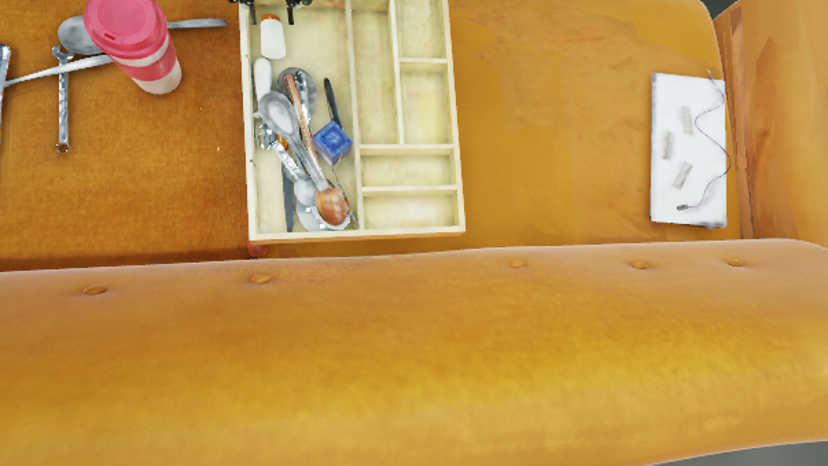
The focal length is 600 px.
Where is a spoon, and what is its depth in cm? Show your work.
Position in the image: (282, 118)
Endpoints: (265, 93), (328, 188)
Size in the image = √((328 − 265)² + (188 − 93)²) = 114 px
True size ≈ 16.0 cm
Distance from the camera = focal length × true size ÷ size in the image = 600 × 16.0 ÷ 114 = 84.2 cm
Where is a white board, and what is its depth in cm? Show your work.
Position in the image: (684, 123)
Endpoints: (690, 226), (691, 77)
Size in the image = √((691 − 690)² + (226 − 77)²) = 149 px
True size ≈ 30.6 cm
Distance from the camera = focal length × true size ÷ size in the image = 600 × 30.6 ÷ 149 = 123.2 cm
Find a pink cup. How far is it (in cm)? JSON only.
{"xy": [150, 77], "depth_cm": 87.2}
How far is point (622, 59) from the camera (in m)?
1.19
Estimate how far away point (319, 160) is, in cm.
88.3
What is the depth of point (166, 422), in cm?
52.2
